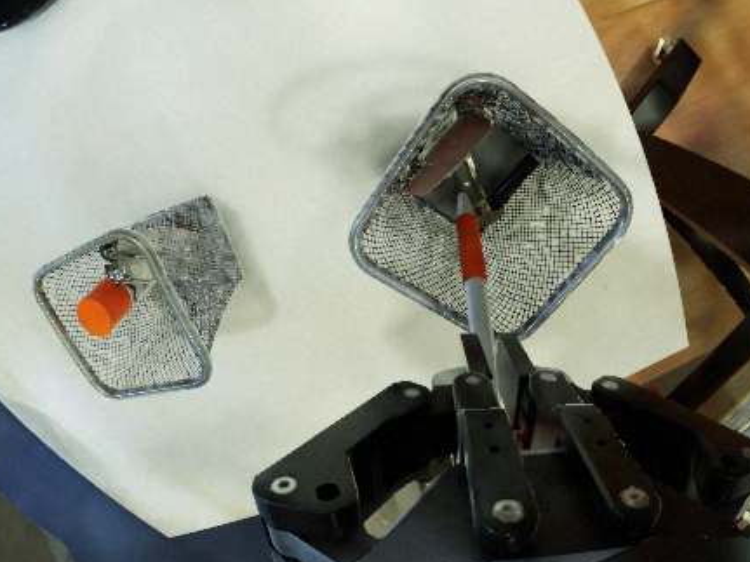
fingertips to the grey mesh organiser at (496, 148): 15 centimetres
